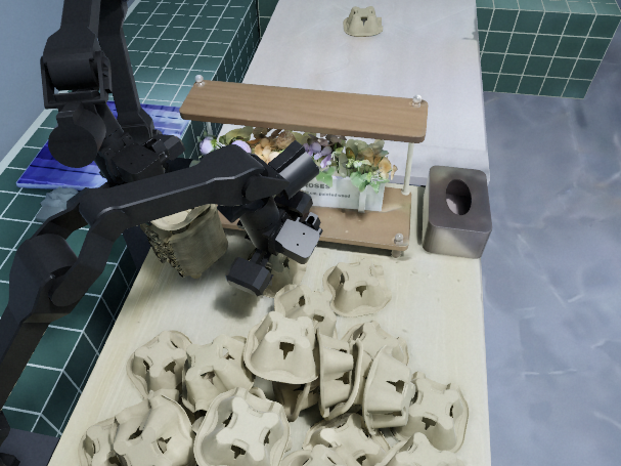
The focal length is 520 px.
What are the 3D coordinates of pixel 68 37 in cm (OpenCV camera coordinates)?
(-31.3, -25.2, 66.6)

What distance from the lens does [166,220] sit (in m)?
0.859

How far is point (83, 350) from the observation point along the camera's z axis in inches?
48.38

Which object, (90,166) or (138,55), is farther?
(138,55)

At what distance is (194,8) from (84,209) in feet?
6.432

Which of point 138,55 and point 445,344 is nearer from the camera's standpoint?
point 445,344

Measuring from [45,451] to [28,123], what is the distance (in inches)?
52.18

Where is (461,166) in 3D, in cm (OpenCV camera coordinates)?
(31.9, -14.0, 111.5)

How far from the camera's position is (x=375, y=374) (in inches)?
27.88

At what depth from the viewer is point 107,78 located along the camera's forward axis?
26.19 inches

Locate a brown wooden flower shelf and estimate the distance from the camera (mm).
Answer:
[388,229], 947 mm

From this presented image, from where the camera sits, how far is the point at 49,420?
112.4 centimetres

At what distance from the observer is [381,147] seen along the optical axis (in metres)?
0.894

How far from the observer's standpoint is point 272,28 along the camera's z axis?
1493 millimetres

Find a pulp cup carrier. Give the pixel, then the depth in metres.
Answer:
(341, 357), 0.704 metres

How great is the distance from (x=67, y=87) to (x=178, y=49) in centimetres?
148.3

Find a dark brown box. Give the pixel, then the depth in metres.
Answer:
(449, 221), 0.916 metres

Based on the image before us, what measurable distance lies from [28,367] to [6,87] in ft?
3.049

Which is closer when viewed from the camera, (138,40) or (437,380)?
(437,380)

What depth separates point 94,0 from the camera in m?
0.732
